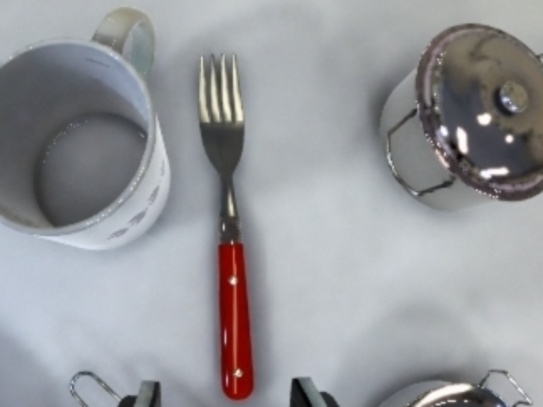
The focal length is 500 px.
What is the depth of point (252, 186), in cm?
28.1
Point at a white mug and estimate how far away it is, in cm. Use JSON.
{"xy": [59, 139], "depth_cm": 27.7}
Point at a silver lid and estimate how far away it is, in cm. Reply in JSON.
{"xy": [478, 109], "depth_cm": 20.6}
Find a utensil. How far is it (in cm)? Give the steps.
Pixel: (230, 265)
Endpoints: (221, 122), (232, 400)
Size in the image = √((232 − 221)² + (400 − 122)²) = 278 px
Real size ≈ 15.5 cm
Distance from the camera = focal length × real size ÷ size in the image = 500 × 15.5 ÷ 278 = 27.9 cm
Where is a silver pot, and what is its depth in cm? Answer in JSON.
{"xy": [403, 134], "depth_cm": 24.8}
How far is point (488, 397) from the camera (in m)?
0.229
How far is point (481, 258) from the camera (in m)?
0.277
